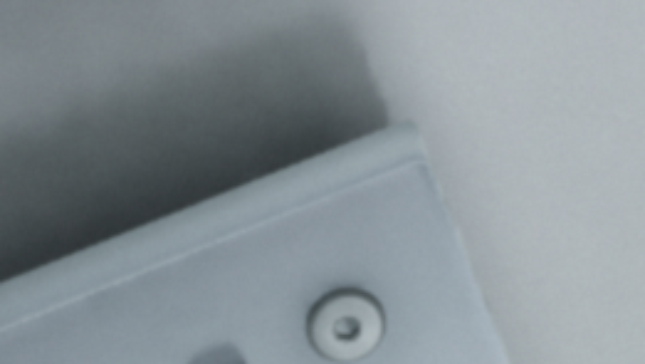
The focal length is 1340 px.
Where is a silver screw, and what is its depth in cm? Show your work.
Location: (339, 335)
Endpoints: (307, 325), (385, 325)
Apparent size = 385 − 307 = 78 px
Actual size ≈ 1.0 cm
Distance = focal length × actual size / apparent size = 1340 × 1.0 / 78 = 17.2 cm
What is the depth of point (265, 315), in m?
0.18
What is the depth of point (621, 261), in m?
0.23
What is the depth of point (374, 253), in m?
0.18
